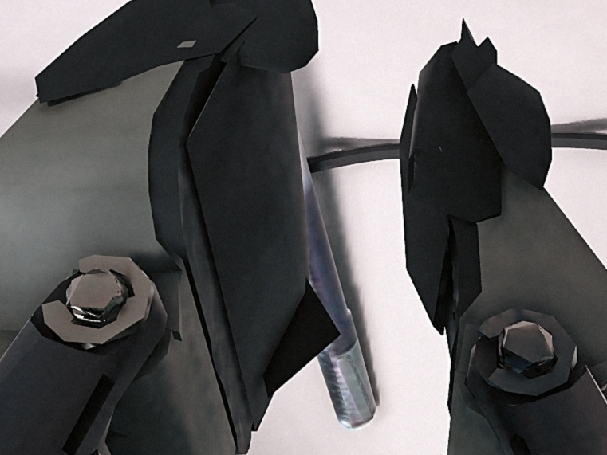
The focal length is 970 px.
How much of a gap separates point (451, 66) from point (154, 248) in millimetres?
48

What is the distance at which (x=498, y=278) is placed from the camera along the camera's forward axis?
98mm

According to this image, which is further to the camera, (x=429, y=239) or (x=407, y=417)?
(x=407, y=417)

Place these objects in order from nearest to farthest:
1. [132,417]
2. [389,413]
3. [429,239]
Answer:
[132,417], [429,239], [389,413]

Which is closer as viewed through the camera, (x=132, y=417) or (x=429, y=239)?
(x=132, y=417)

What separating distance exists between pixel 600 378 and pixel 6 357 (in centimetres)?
5.2

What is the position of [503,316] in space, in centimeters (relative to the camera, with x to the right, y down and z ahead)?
(1.8, 0.8, 8.5)

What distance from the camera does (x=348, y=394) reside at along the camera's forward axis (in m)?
0.280

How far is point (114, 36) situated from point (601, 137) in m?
0.146

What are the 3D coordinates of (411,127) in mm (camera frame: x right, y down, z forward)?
(13, -12, 117)

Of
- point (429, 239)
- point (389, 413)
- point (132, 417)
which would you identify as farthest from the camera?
point (389, 413)

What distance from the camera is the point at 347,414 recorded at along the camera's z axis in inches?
11.35

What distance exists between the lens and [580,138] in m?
0.213

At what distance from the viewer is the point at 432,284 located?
0.360ft

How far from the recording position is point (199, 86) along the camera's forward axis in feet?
0.296

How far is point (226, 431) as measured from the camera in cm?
11.3

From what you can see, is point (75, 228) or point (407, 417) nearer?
point (75, 228)

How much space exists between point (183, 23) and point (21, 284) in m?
0.029

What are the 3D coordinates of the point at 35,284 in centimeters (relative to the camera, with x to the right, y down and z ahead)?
(-2.5, 0.5, 9.2)

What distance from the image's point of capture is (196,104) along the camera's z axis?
90mm

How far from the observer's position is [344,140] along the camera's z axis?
22.6cm

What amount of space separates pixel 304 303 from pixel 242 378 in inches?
0.65
